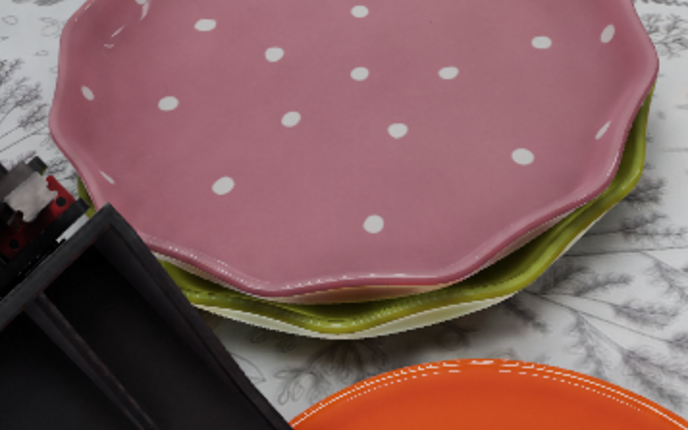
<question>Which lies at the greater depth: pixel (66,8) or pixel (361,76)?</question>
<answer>pixel (66,8)</answer>
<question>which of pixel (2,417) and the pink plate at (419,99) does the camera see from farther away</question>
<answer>pink plate at (419,99)</answer>
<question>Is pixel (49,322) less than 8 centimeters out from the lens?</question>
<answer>nope</answer>
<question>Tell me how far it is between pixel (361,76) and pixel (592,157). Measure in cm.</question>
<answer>8.3</answer>
